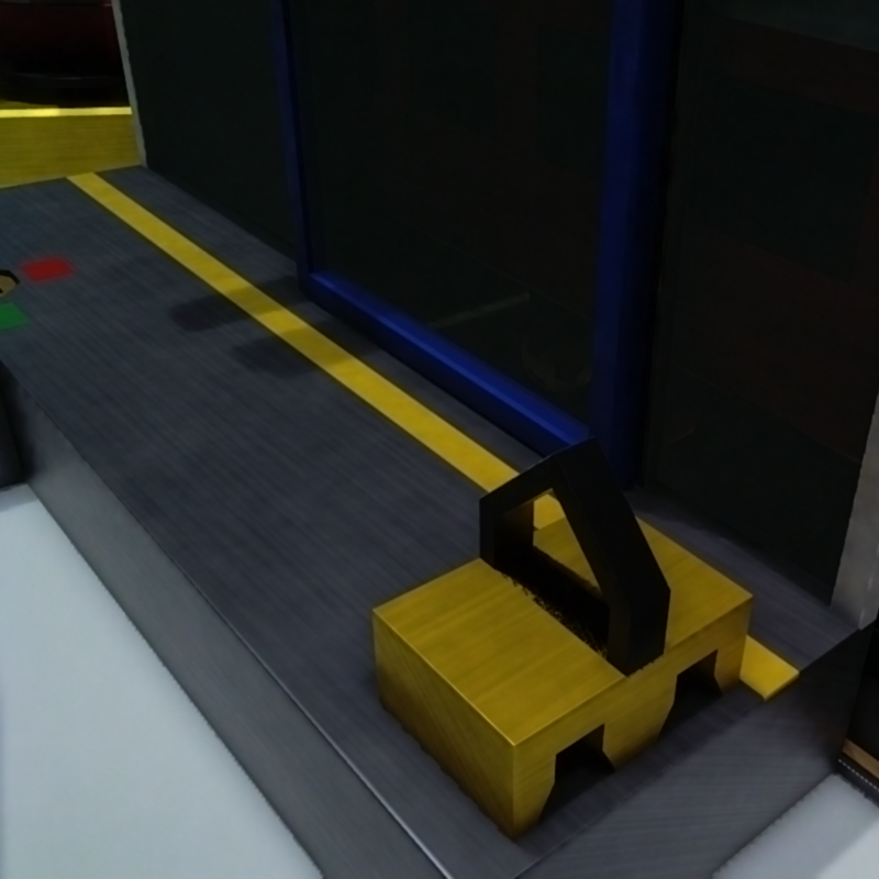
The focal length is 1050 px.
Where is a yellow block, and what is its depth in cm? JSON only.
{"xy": [616, 652], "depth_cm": 12.8}
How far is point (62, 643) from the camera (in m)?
0.203
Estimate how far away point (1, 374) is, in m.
0.225
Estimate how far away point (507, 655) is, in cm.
13.1
